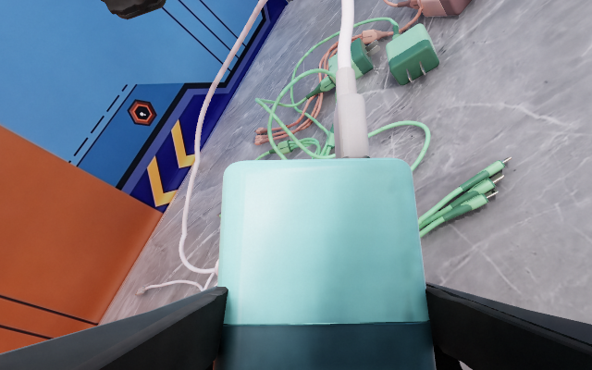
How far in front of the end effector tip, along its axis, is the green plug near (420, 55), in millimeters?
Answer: 252mm
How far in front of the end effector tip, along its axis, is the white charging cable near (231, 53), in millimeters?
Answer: 164mm
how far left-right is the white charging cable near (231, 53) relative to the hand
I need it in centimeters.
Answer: left by 4.8cm
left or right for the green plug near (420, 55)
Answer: right
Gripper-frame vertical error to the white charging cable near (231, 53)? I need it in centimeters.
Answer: up by 8.1cm
